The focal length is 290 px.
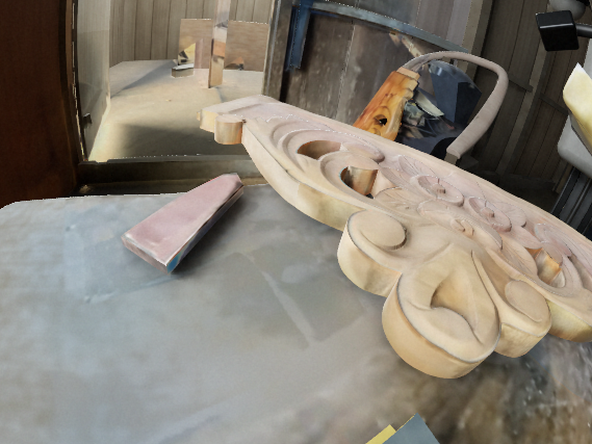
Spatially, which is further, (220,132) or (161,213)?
(220,132)

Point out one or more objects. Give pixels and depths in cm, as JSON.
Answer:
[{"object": "small pink sanding block", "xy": [183, 219], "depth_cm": 16.5}, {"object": "carved wooden panel", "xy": [520, 258], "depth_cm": 17.1}, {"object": "orange carved panel", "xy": [393, 111], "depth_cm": 71.0}]

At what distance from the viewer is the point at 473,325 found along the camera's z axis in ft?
0.382

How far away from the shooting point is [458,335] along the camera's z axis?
11.1 cm

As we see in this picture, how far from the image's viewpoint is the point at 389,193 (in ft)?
0.683

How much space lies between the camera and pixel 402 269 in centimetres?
14.4

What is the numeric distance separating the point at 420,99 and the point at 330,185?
74.3 cm

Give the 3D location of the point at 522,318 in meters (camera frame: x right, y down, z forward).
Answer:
(0.122, 0.053, 0.120)

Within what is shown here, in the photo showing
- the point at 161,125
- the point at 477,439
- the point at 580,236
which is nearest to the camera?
the point at 477,439

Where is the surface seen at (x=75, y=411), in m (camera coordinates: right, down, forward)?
(-0.084, 0.075, 0.075)

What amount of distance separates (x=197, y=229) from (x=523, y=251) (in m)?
0.231

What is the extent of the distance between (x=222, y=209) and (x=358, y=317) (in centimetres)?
10.6

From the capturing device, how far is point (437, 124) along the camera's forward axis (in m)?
0.752

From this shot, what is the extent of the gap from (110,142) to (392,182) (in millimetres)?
1488

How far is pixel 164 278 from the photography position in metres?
0.142

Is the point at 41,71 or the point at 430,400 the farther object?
the point at 41,71

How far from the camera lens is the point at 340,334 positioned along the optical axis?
0.440 ft

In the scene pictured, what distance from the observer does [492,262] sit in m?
0.165
